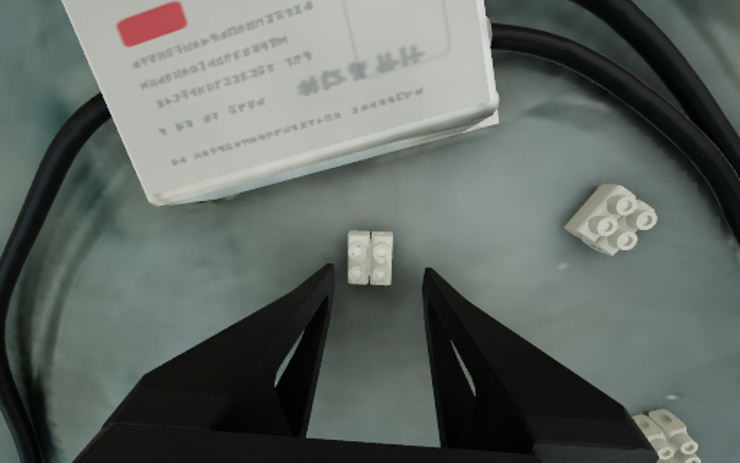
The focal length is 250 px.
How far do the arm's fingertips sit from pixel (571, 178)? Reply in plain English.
About 0.099 meters straight-line.
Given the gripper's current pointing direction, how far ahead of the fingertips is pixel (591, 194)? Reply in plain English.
Pixel (591, 194): 0.022 meters.
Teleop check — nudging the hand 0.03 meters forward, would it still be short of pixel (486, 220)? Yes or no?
no
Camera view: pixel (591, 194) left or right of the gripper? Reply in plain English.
From what I can see, right.
